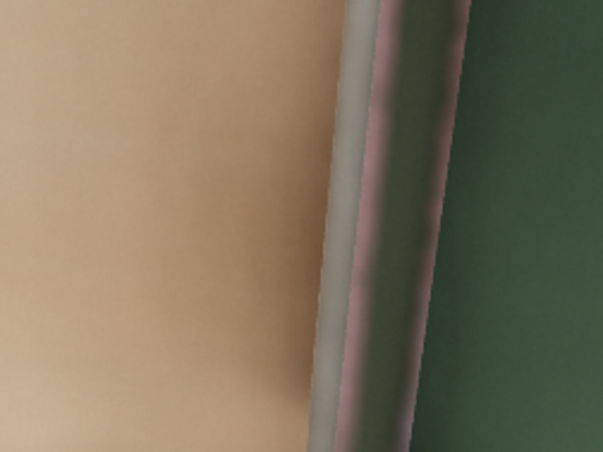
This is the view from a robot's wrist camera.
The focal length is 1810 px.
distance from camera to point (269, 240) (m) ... 0.095
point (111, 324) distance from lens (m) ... 0.100
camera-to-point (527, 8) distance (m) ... 0.078
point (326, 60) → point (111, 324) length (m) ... 0.021
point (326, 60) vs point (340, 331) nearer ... point (340, 331)
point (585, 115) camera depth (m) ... 0.081
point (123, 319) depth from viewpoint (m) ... 0.099
